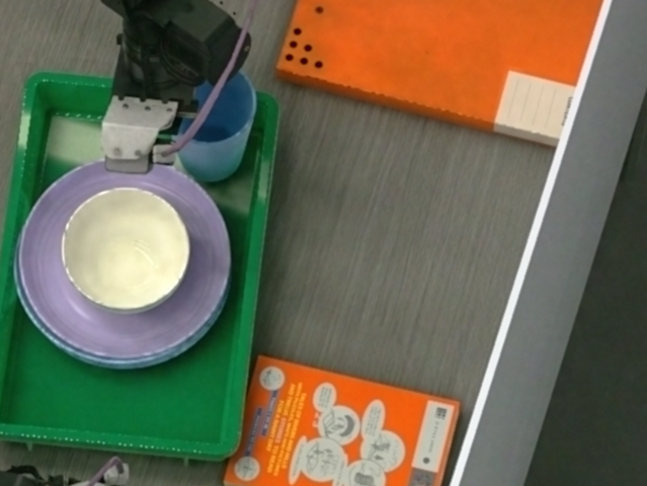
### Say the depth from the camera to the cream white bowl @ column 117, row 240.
283 cm

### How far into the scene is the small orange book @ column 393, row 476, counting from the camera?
275 cm

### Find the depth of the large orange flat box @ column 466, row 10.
295 cm

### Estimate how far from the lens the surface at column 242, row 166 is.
290 cm

